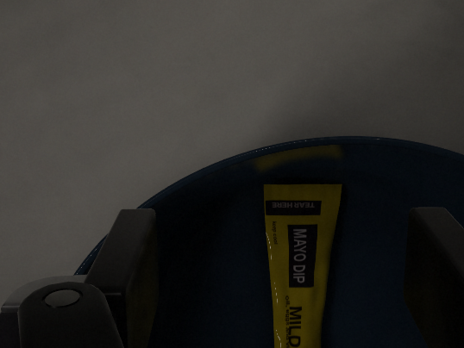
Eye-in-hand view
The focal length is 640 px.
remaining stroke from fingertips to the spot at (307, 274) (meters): 0.085
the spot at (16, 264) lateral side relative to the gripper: left
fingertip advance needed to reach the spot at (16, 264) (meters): 0.098
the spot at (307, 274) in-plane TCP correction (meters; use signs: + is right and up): 0.016, -0.048
